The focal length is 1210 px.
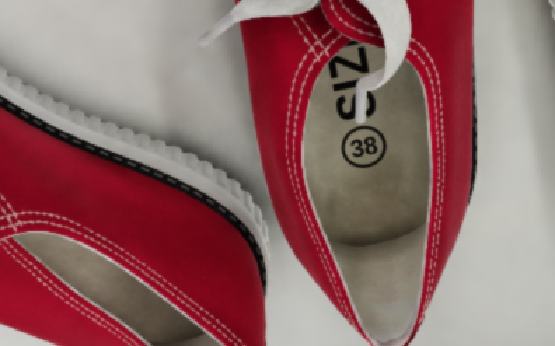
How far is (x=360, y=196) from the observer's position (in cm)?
37.2

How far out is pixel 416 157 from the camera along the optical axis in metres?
0.367

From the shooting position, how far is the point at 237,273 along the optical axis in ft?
1.137

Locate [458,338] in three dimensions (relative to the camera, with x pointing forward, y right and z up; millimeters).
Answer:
(416, 62, -57)

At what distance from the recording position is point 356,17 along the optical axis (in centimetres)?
29.6

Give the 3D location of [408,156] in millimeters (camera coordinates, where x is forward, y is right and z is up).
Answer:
(367, 40, 5)

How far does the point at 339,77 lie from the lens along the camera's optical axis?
1.169 ft

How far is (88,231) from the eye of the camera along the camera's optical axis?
319mm

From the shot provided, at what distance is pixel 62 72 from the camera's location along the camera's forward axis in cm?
36.9

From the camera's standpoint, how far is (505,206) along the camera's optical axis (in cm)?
39.6

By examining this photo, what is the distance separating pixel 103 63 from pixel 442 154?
112 mm

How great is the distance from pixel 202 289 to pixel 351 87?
0.246 ft

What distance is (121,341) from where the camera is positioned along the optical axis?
0.341 m

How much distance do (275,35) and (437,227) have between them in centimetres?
6.7

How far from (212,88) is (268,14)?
8.0cm

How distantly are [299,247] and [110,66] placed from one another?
8.4cm

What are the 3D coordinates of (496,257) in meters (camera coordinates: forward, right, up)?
(0.404, 0.073, -0.028)

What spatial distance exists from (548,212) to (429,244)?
89mm
